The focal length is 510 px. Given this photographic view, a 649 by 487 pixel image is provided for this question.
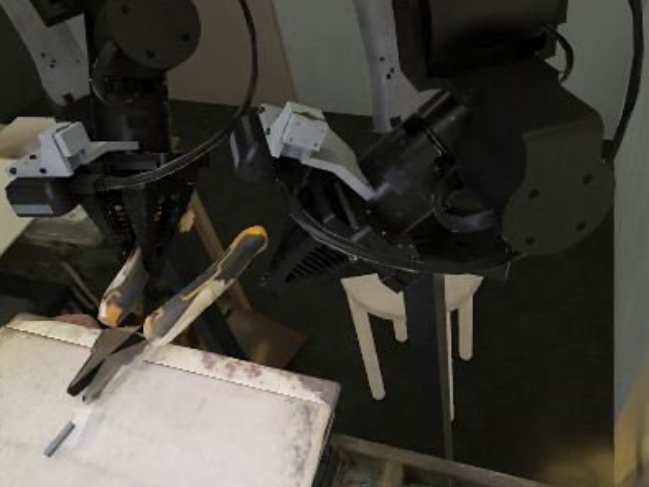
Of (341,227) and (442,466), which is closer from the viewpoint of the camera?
(341,227)

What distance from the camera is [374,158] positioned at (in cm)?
31.1

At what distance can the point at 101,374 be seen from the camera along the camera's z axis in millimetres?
367

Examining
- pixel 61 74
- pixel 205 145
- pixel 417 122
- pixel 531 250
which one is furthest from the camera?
pixel 61 74

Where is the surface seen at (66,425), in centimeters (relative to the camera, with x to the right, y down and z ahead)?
(-17.6, 12.4, 36.4)

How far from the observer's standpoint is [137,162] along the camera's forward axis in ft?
1.261

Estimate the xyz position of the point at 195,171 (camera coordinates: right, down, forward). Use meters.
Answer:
(-0.103, -0.058, 0.411)

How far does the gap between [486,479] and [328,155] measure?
0.501m

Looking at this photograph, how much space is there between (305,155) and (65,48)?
0.474 metres

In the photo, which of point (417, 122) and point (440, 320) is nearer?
point (417, 122)

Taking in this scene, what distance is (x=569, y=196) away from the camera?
0.231 m

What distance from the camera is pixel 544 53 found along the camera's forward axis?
271mm

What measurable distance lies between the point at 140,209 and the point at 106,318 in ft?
0.280

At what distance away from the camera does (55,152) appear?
321mm

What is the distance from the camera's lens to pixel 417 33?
25.4 cm

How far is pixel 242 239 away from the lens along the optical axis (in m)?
0.409

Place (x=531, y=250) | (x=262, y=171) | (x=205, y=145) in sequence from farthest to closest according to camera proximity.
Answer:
(x=205, y=145) → (x=262, y=171) → (x=531, y=250)

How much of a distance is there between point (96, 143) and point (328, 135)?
0.547 ft

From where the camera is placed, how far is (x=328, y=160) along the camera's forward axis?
0.282 metres

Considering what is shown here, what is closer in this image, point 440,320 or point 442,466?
point 442,466

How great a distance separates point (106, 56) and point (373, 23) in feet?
0.722

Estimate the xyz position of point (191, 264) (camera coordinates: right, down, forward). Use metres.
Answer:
(-0.236, 0.036, 0.925)

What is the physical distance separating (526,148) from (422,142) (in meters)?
0.090
